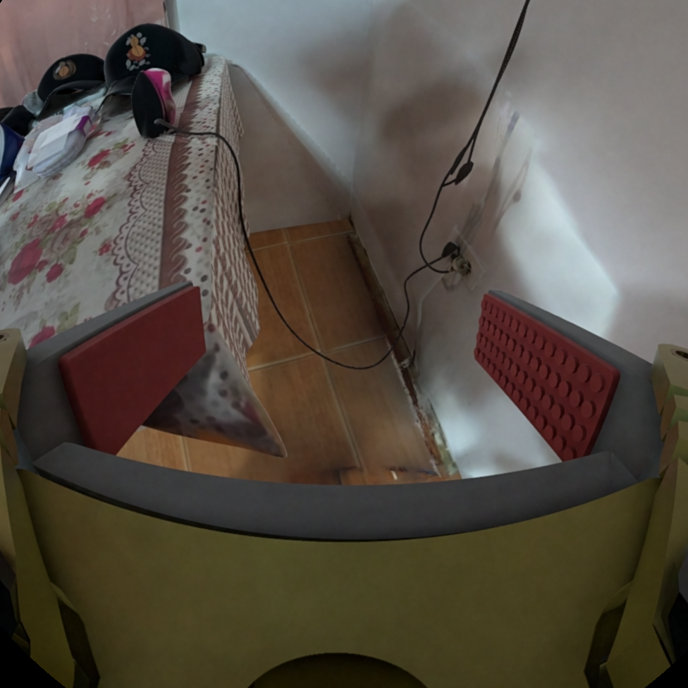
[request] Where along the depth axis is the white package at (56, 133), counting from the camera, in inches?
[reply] 11.7 inches
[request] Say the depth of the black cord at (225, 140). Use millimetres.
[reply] 338 millimetres
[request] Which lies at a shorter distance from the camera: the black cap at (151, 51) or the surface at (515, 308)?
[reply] the surface at (515, 308)
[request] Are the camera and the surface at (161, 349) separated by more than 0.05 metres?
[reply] yep
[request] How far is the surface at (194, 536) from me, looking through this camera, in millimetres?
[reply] 16 millimetres
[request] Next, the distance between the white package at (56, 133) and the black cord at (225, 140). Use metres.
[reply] 0.328 metres
